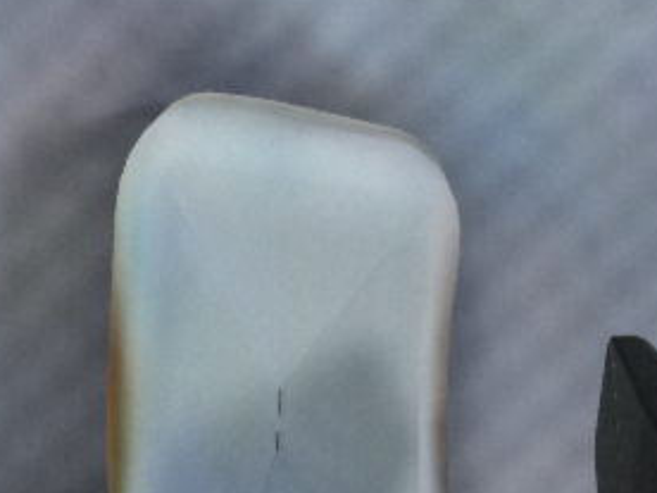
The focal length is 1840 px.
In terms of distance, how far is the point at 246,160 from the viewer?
18.7 centimetres

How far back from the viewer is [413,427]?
190 millimetres

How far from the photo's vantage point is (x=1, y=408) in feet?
0.719

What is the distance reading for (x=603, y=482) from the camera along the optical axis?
16.0 centimetres

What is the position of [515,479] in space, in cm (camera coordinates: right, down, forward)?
(2.3, 2.8, 22.1)

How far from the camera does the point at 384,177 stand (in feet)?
0.619

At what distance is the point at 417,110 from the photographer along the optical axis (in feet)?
0.706

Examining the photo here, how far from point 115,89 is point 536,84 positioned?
0.049 meters

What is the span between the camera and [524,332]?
0.219 metres

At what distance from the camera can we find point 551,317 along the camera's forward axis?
0.219 metres

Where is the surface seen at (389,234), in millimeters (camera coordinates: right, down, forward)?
(6, -1, 187)

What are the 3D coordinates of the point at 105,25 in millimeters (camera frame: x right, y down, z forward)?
(-26, -26, 213)

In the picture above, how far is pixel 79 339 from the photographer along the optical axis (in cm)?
21.8

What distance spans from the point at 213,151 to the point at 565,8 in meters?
0.051

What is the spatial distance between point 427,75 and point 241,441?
52 mm
